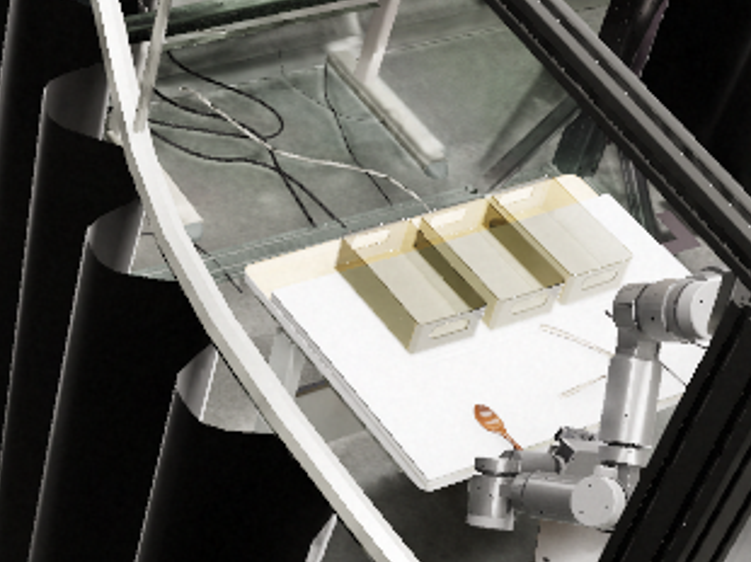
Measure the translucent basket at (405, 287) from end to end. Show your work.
Real size ≈ 28.2 cm
Endpoints: (356, 230), (459, 341)
Size in the image = √((459 - 356)² + (341 - 230)²) = 151 px
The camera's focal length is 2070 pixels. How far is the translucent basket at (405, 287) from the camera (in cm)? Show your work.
Distance from the camera = focal length × real size / size in the image = 2070 × 28.2 / 151 = 386.6 cm
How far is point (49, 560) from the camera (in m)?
1.772
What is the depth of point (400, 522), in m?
4.254
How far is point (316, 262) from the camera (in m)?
3.815
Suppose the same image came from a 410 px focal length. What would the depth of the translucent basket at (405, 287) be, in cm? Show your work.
Distance from the camera = focal length × real size / size in the image = 410 × 28.2 / 151 = 76.6 cm
